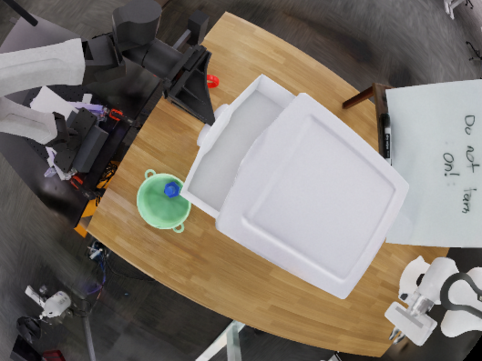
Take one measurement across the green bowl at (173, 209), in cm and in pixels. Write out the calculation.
True span ≈ 15.5 cm
Edges: (137, 192), (190, 210)
Span in pixels = sqrt((190 - 137)^2 + (210 - 192)^2) = 56 px
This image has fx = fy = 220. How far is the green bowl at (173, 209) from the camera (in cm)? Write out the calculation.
Distance from the camera = focal length * true span / span in pixels = 220 * 15.5 / 56 = 60.9 cm
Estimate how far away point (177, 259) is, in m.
0.631
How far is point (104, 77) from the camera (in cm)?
32.2
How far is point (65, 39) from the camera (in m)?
0.687
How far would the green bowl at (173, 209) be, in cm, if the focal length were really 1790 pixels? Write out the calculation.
Distance from the camera = focal length * true span / span in pixels = 1790 * 15.5 / 56 = 495.4 cm
